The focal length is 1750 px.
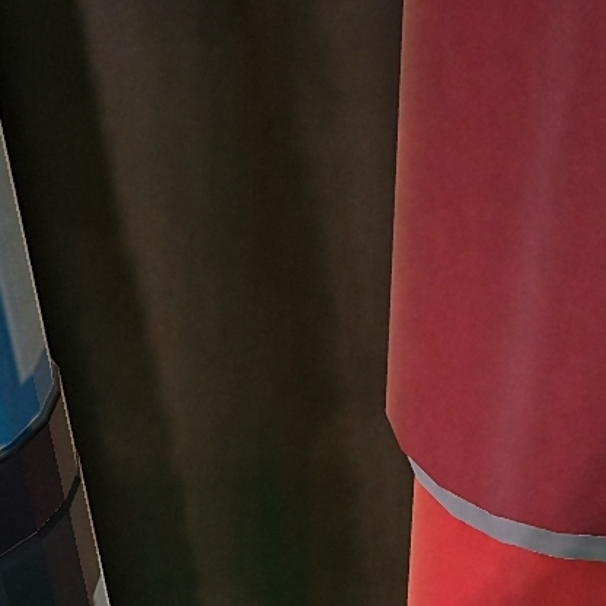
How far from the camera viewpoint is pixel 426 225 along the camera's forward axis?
75mm

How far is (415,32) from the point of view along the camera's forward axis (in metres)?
0.07

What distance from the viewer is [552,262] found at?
7.1cm

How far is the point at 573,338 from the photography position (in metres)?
0.07

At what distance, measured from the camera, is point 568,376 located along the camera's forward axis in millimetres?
73

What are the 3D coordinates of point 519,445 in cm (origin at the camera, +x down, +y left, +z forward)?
(0.6, -0.9, 7.6)

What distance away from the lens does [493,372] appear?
7.5cm

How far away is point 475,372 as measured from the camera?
76 millimetres

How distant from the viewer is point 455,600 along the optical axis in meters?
0.09

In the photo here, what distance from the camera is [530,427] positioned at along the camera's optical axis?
2.97 inches
